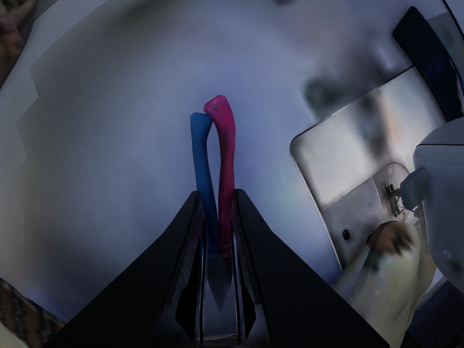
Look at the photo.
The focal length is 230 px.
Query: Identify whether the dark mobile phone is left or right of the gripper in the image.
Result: right
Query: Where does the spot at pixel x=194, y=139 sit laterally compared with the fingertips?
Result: left: 1.0 cm
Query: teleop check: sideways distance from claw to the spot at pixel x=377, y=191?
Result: right: 13.6 cm
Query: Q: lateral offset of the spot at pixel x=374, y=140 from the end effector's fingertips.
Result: right: 12.9 cm
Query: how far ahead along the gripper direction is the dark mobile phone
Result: 10.8 cm
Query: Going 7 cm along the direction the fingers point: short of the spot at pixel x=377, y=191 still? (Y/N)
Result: N
